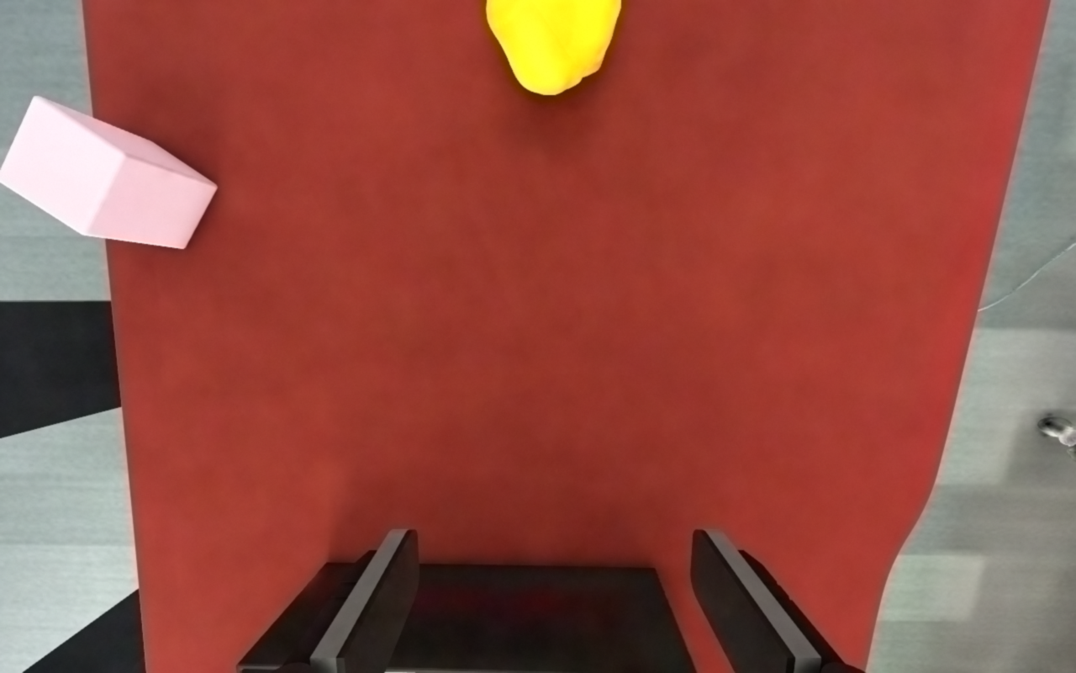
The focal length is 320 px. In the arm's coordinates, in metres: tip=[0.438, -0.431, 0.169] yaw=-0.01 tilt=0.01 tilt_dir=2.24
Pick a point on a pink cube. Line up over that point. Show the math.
Pink cube: at (105, 165)
Where the gripper would land: (546, 410)
Offset right in the picture ≈ -0.226 m
Offset up in the picture ≈ 0.146 m
Picture right, in the arm's axes = (cos(yaw), sin(yaw)) = (cos(-0.01), sin(-0.01)) = (1.000, -0.010)
Picture up, in the arm's axes = (-sin(yaw), cos(yaw)) = (0.010, 1.000)
Move = offset right × picture right + offset up × picture up = -0.226 × (1.000, -0.010) + 0.146 × (0.010, 1.000) = (-0.225, 0.148) m
New position = tip + move = (0.438, -0.431) + (-0.225, 0.148) = (0.213, -0.283) m
Length of the move = √((-0.225)² + 0.148²) = 0.269 m
Lined up before moving (within 0.02 m)? 0.269 ≥ 0.02, so no
